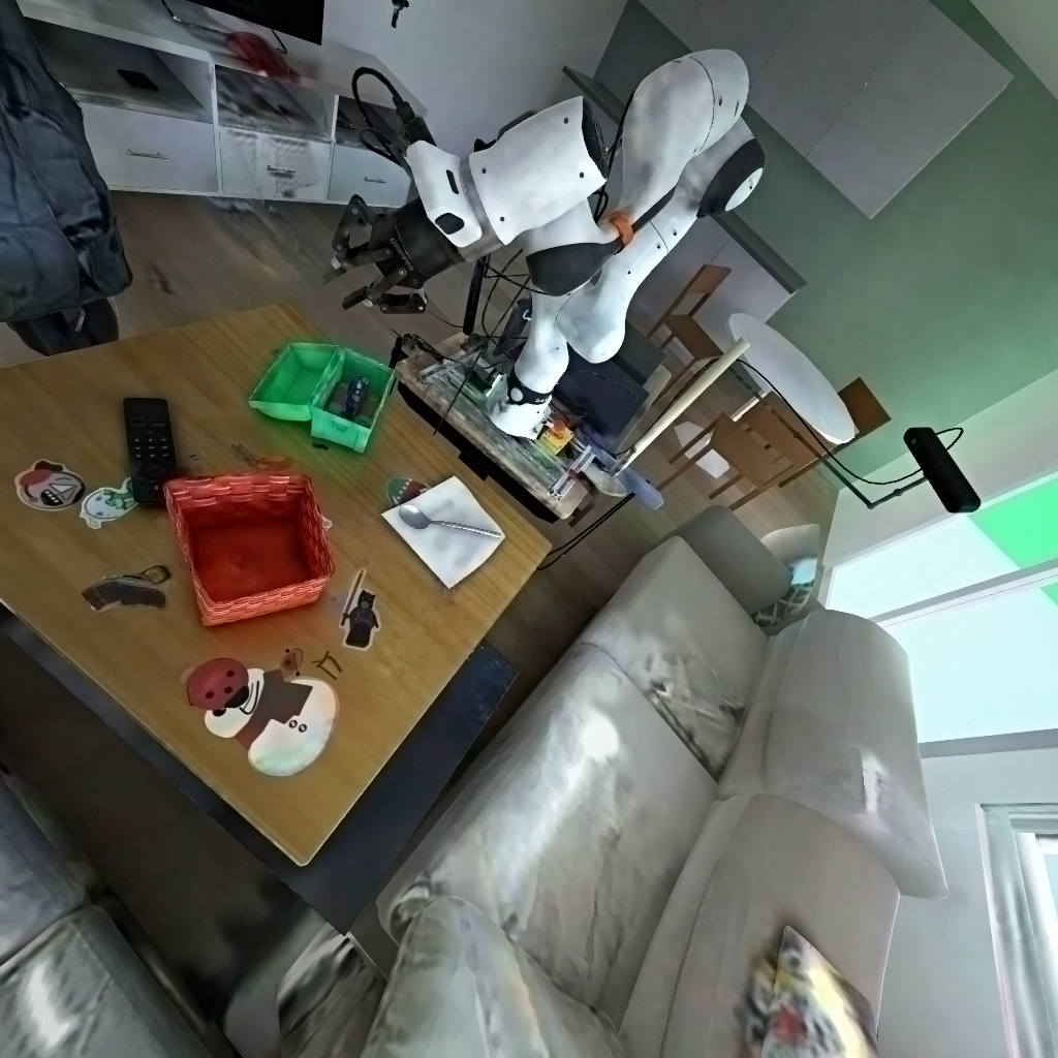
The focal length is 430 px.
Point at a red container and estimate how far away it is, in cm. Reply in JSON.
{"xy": [281, 554], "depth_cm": 51.3}
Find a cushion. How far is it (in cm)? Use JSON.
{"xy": [758, 617], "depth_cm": 186.9}
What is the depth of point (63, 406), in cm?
48.4
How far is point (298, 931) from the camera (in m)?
1.015
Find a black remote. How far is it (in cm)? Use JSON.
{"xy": [159, 461], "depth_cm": 49.1}
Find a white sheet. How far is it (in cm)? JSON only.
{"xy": [453, 548], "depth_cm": 62.7}
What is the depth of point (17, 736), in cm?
96.3
